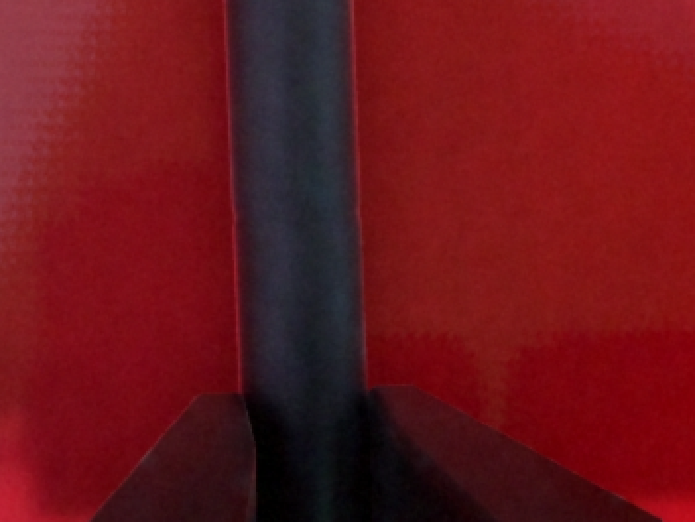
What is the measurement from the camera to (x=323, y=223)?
10.4 centimetres

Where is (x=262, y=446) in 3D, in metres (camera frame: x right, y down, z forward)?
(-0.007, 0.016, 0.104)

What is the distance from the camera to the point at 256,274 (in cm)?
10.5

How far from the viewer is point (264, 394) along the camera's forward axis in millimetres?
104

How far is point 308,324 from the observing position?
103 millimetres

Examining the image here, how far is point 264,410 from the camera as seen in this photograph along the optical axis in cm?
10.4

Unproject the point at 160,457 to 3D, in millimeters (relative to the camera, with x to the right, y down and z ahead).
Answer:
(-14, 14, 89)

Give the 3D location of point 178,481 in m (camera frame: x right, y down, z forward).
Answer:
(-0.012, 0.015, 0.085)

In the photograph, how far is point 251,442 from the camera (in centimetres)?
9.3

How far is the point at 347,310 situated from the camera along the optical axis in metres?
0.105

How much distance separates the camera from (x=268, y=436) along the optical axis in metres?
0.104

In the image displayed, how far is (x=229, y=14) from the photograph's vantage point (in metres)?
0.107
